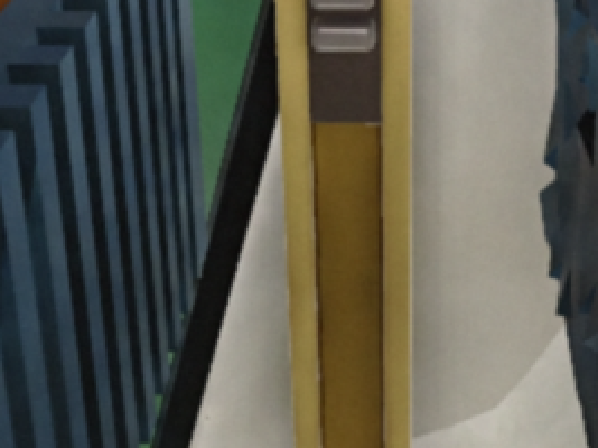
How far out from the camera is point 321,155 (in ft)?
0.341

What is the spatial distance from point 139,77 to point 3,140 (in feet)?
0.067

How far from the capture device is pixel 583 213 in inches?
2.47

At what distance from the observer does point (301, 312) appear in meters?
0.109

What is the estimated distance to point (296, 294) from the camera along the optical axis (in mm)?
109

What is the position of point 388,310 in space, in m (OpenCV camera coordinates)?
(0.008, 0.007, 0.109)

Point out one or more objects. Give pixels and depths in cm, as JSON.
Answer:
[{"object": "thin yellow strip", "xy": [354, 337], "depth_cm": 11.2}]

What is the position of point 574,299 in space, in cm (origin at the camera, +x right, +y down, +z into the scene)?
(1.4, 0.4, 6.6)

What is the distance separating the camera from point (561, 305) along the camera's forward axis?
0.230 ft

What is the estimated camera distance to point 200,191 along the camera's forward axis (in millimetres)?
81

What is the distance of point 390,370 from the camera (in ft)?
0.367

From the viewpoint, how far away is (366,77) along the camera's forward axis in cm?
10.0
